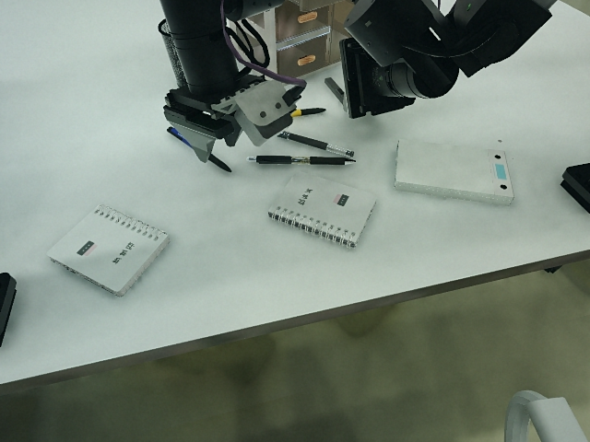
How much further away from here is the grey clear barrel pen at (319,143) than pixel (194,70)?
158 millimetres
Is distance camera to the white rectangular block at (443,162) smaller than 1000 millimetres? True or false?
true
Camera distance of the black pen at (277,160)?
513 millimetres
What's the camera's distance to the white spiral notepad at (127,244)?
416 millimetres
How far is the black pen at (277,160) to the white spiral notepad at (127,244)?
218 millimetres
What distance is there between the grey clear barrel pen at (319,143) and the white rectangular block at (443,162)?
170 millimetres
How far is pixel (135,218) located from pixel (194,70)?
185 millimetres
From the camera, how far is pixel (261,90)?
354 millimetres
